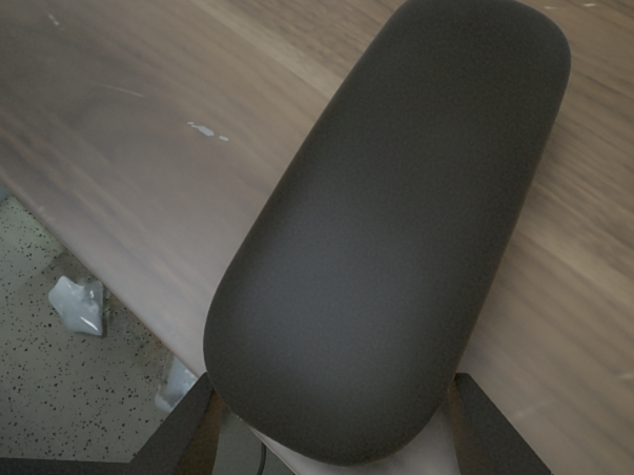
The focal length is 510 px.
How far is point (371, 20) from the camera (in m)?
0.222
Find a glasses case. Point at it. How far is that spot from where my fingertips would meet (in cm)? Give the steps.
Where the fingertips would meet: pixel (329, 385), depth ≈ 13.7 cm
Glasses case: pixel (290, 342), depth ≈ 11.5 cm
Forward = object depth - fingertip depth = 11.5 - 13.7 = -2.2 cm
Right of the fingertips ≈ -0.9 cm
Down from the fingertips ≈ -1.6 cm
Distance = sqrt(forward^2 + right^2 + down^2) = sqrt((-2.2)^2 + (-0.9)^2 + (-1.6)^2) = 2.9 cm
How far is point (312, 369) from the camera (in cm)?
11.3
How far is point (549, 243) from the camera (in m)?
0.178
